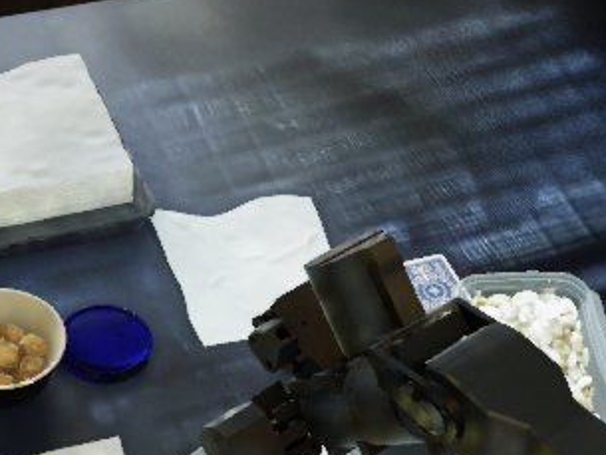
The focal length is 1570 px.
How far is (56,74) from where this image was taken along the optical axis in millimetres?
1594

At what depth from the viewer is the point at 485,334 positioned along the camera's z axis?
0.93 meters

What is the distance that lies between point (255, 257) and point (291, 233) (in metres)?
0.05

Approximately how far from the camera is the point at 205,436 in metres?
1.02

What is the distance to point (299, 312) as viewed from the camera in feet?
3.39

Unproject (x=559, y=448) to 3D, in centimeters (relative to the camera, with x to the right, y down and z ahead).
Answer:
(13.8, 11.9, 86.5)

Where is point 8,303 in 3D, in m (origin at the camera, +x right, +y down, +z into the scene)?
(-0.266, 0.069, 1.417)

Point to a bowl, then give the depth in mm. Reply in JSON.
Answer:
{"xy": [6, 306], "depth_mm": 1419}

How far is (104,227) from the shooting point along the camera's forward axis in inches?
60.18

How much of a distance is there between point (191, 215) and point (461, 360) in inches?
28.45

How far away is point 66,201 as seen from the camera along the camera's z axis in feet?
5.00

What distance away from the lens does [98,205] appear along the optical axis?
1.55m

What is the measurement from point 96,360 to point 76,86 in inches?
12.17

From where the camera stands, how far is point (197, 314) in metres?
1.50

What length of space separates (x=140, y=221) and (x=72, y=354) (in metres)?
0.17
